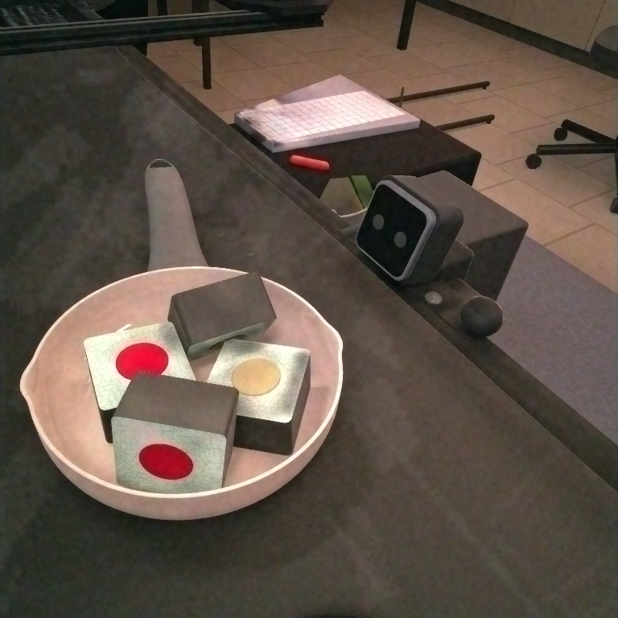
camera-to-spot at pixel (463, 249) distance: 12.3 inches
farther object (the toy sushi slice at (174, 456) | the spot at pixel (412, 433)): The spot at pixel (412, 433)
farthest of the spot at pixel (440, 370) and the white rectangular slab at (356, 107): The white rectangular slab at (356, 107)
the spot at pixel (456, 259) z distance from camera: 12.1 inches
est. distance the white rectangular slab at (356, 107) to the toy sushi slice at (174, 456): 40.7 inches
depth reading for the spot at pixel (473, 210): 34.4 inches
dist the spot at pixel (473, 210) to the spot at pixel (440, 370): 26.7 inches
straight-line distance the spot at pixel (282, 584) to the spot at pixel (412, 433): 3.2 inches
